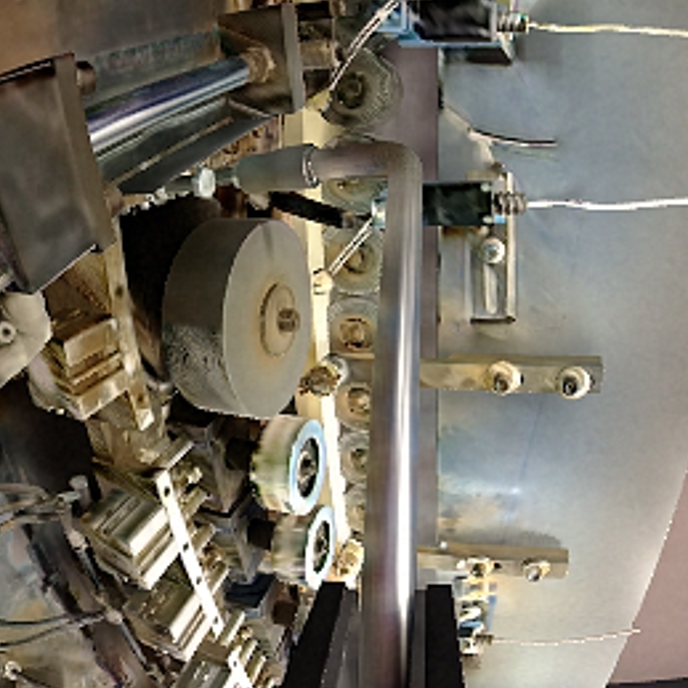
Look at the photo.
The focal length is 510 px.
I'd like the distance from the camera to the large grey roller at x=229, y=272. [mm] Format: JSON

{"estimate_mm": 259}

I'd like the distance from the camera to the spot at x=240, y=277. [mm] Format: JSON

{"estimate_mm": 268}

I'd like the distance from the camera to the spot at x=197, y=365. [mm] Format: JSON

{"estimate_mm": 269}

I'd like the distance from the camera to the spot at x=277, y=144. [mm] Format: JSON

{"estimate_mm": 333}

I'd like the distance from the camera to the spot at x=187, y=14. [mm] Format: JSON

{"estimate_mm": 212}

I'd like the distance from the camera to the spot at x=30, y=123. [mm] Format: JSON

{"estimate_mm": 99}

